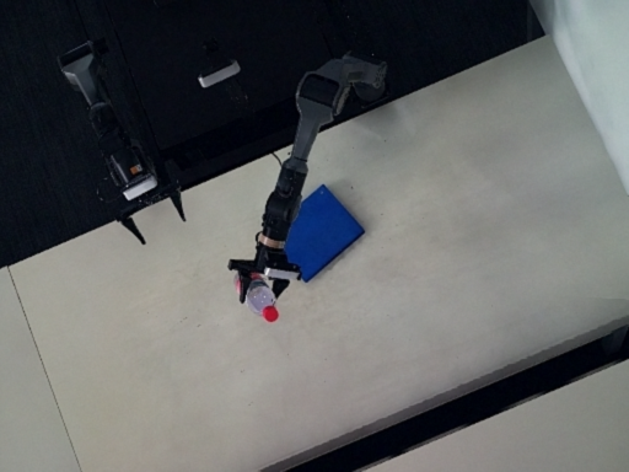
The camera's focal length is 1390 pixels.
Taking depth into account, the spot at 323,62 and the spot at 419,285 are 0.62 metres apart.
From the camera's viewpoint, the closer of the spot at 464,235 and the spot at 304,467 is the spot at 464,235.
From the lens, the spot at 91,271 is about 3.38 metres away.
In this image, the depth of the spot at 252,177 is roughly 3.38 metres.
